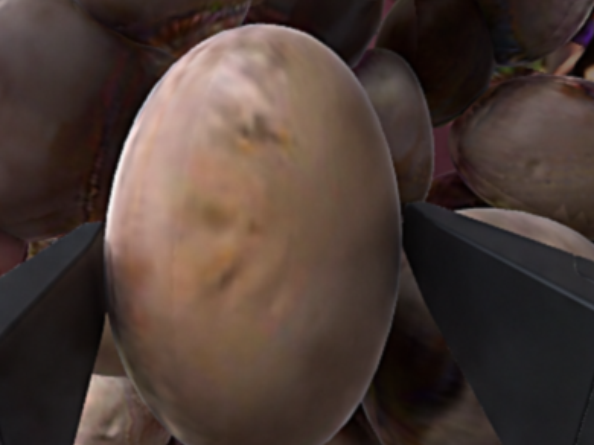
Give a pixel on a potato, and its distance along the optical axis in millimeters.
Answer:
(308, 250), 91 millimeters

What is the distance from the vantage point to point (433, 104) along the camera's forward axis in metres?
0.18

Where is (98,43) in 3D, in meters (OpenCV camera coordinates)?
(-0.051, -0.046, 0.127)

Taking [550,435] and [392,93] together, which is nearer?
[550,435]

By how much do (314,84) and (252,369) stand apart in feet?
0.17

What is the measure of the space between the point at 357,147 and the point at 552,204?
9.5cm

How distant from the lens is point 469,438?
138mm

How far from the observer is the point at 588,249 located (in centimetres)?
14.7

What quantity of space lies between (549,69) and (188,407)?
0.17 metres

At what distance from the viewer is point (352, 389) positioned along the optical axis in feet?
0.34

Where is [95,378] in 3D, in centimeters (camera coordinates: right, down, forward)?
(-8.0, 6.2, 20.7)

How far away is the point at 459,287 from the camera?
96 mm

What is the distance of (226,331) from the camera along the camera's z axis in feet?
0.29

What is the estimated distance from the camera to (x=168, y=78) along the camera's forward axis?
0.09m

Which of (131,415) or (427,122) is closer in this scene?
(427,122)

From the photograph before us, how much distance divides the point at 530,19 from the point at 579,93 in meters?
0.03

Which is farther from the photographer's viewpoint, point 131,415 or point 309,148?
point 131,415

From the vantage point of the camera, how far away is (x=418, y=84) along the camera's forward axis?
168 millimetres
